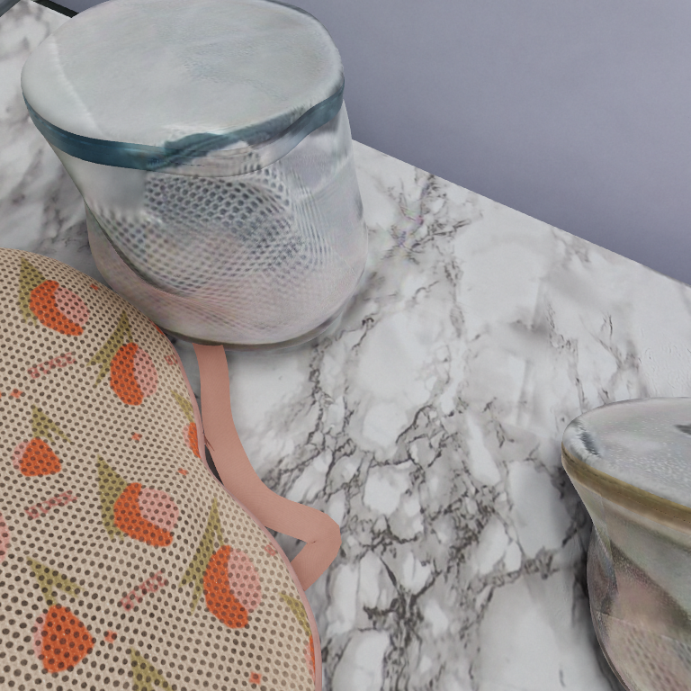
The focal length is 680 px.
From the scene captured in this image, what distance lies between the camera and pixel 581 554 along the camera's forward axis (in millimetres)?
393

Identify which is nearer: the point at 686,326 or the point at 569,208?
the point at 686,326

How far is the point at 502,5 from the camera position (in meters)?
0.499

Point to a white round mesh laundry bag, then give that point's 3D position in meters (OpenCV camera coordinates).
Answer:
[251,188], at (-0.041, -0.068, 0.295)

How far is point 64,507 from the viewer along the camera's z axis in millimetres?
276

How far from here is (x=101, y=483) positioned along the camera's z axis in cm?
29.0

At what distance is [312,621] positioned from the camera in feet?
0.924

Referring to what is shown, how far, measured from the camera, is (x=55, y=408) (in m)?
0.307

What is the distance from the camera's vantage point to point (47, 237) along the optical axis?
1.313 ft

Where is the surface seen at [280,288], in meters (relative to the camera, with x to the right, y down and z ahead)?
(-0.034, -0.030, 0.352)

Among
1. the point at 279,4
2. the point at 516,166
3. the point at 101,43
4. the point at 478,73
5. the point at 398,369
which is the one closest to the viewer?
the point at 101,43

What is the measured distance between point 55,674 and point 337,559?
0.149m

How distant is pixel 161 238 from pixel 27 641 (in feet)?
0.542

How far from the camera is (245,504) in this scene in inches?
12.41

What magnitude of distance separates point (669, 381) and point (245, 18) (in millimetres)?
384

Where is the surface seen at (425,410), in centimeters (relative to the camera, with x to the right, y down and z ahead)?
(4.9, 4.0, 41.6)

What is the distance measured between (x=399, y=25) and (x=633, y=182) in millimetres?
240

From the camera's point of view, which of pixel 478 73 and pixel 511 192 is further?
pixel 511 192
